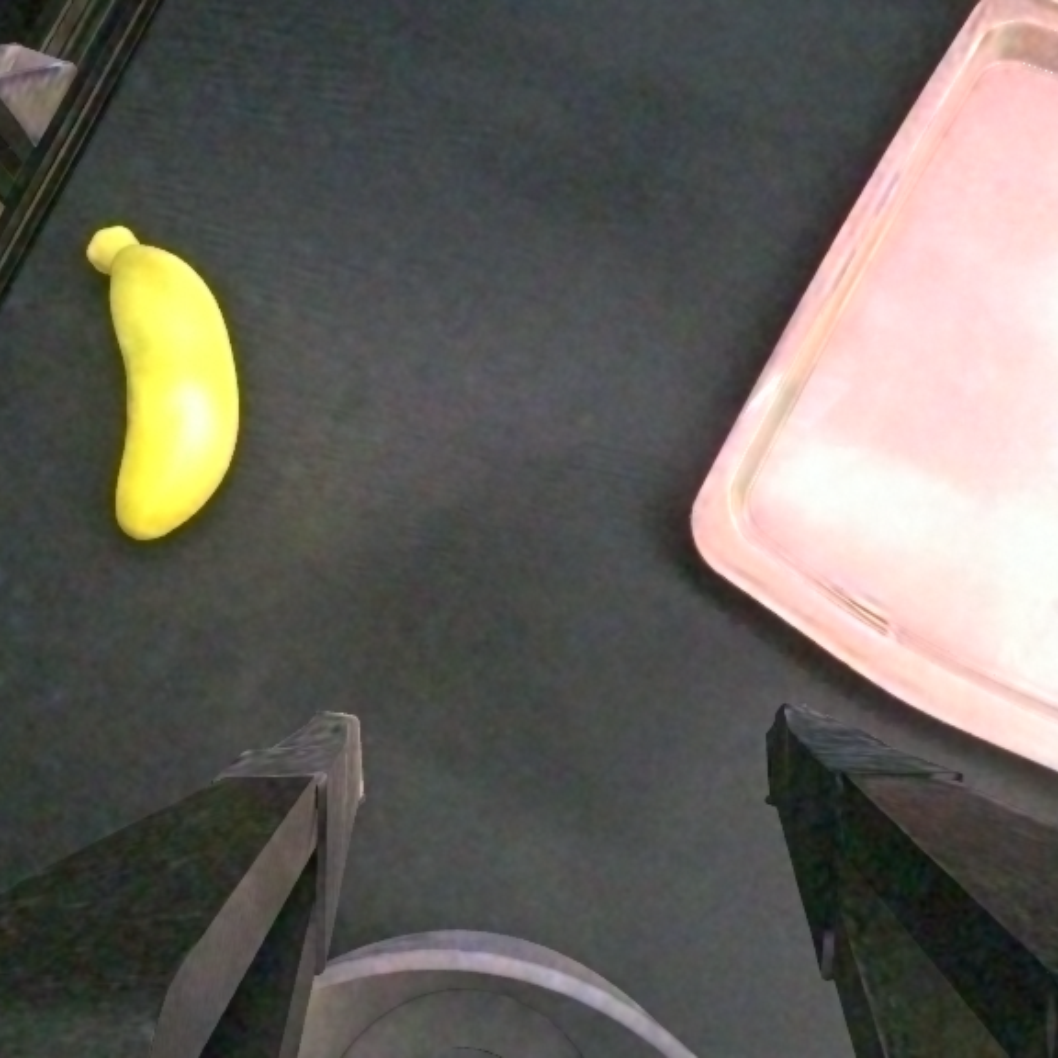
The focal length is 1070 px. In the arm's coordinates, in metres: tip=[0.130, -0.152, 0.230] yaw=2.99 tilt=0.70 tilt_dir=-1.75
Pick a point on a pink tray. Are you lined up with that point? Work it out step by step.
Pink tray: pixel (1031, 259)
Going straight down, the gripper lands at: (539, 752)
Error right in the picture ~ 0.147 m
Error up in the picture ~ 0.150 m
Picture right, in the arm's axes = (cos(yaw), sin(yaw)) = (cos(2.99), sin(2.99)) = (-0.989, 0.151)
Picture up, in the arm's axes = (-sin(yaw), cos(yaw)) = (-0.151, -0.989)
Move = error right * picture right + error up * picture up = 0.147 * (-0.989, 0.151) + 0.150 * (-0.151, -0.989) = (-0.168, -0.126) m
Goal = tip + move = (0.130, -0.152) + (-0.168, -0.126) = (-0.038, -0.278) m
Length of the move = sqrt((-0.168)**2 + (-0.126)**2) = 0.210 m
Lined up (within 0.02 m)? 0.210 >= 0.02, so no
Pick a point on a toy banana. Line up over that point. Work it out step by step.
Toy banana: pixel (164, 337)
Going straight down, the gripper lands at: (539, 752)
Error right in the picture ~ -0.103 m
Error up in the picture ~ 0.107 m
Picture right, in the arm's axes = (cos(yaw), sin(yaw)) = (cos(2.99), sin(2.99)) = (-0.989, 0.151)
Picture up, in the arm's axes = (-sin(yaw), cos(yaw)) = (-0.151, -0.989)
Move = error right * picture right + error up * picture up = -0.103 * (-0.989, 0.151) + 0.107 * (-0.151, -0.989) = (0.086, -0.121) m
Goal = tip + move = (0.130, -0.152) + (0.086, -0.121) = (0.216, -0.273) m
Length of the move = sqrt(0.086**2 + (-0.121)**2) = 0.148 m
Lined up before moving (within 0.02 m)? 0.148 >= 0.02, so no
